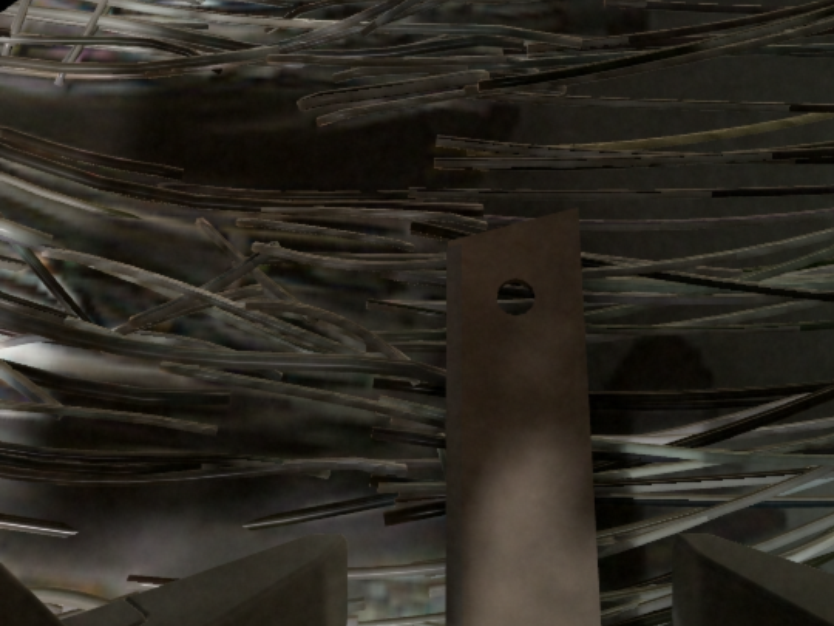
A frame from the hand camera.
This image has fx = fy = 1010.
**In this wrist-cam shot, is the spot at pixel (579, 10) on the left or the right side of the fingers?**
Right.

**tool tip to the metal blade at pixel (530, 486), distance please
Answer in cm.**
Around 1.4 cm.

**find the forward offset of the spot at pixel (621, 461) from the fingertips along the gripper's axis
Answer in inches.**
Around 1.2 in.

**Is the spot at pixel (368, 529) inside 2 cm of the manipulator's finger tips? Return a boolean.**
False

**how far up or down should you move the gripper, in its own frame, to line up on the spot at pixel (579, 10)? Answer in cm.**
Up by 7.4 cm.

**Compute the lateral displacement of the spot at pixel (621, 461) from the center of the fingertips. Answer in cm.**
Right by 1.6 cm.

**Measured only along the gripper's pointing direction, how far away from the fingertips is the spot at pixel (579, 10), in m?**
Around 0.060 m.

